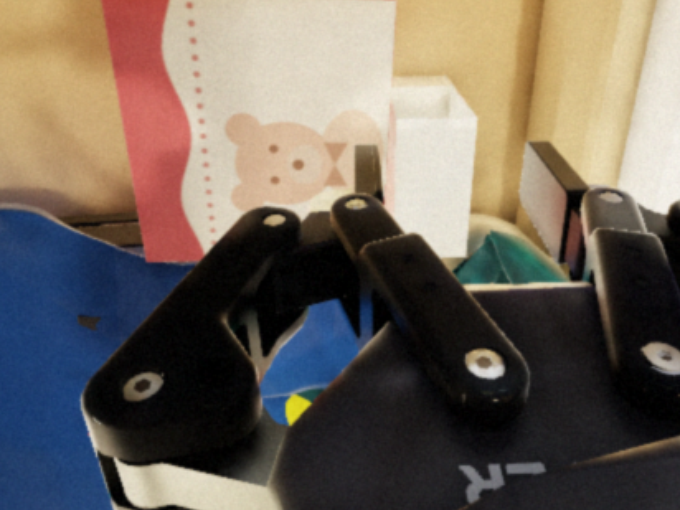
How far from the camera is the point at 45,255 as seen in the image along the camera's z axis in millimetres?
297

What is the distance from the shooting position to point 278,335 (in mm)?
125

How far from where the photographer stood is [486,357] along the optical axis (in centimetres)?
7.8

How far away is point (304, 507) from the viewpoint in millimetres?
72

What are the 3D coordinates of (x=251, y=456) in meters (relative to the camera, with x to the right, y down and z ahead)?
(-0.011, 0.027, 0.084)

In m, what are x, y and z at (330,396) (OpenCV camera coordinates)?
(0.000, 0.019, 0.084)

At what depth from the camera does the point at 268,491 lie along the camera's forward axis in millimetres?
80

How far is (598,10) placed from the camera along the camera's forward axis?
0.702ft

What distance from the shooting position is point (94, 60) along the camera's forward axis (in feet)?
0.936

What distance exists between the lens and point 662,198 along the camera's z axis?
0.701ft

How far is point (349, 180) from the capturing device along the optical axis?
25.7 cm

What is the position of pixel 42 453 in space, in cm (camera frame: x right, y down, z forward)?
(-16.1, 10.3, 34.1)
